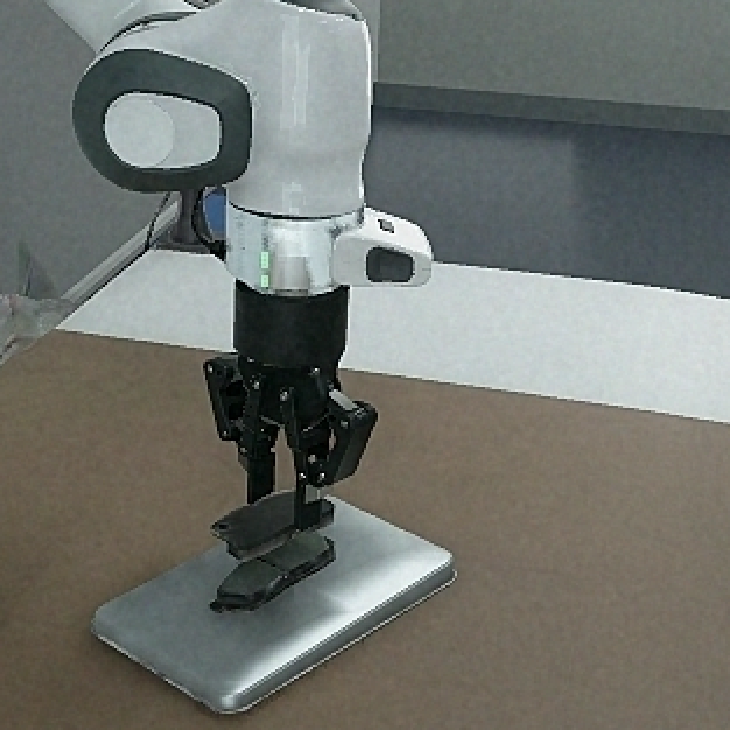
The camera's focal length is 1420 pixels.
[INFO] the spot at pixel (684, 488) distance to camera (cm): 116
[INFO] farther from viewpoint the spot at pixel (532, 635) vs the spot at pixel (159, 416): spot at pixel (159, 416)
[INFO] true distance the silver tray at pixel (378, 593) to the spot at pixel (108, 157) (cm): 35
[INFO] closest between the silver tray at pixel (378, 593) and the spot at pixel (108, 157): spot at pixel (108, 157)
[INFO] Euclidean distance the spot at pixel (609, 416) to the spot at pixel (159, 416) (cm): 40
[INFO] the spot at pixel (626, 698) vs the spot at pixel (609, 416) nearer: spot at pixel (626, 698)
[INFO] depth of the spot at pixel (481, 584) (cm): 101
